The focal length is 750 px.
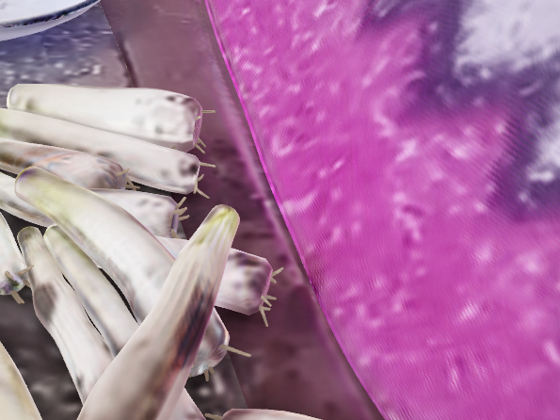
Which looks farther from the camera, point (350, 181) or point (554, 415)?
point (350, 181)

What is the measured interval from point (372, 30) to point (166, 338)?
0.10m

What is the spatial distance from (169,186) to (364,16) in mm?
67

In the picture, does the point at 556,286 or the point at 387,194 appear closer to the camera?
the point at 556,286

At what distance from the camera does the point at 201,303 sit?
0.14 meters

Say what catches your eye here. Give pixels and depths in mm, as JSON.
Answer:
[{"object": "white stalk", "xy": [138, 408], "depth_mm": 123}]

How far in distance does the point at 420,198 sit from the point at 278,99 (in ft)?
0.20

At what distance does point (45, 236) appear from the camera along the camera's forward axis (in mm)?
170

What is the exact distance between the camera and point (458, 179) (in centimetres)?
16.4

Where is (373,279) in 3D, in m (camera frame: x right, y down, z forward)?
(0.020, 0.015, 0.165)

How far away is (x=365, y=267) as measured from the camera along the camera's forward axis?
16.7 centimetres

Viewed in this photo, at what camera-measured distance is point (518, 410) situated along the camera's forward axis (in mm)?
134

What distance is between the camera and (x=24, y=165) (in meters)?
0.20

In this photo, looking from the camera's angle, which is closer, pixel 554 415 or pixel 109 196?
pixel 554 415

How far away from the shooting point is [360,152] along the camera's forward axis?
179 mm

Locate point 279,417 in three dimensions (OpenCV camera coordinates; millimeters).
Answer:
(0, 36, 132)

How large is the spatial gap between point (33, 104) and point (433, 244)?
4.87 inches

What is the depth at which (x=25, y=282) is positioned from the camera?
163mm
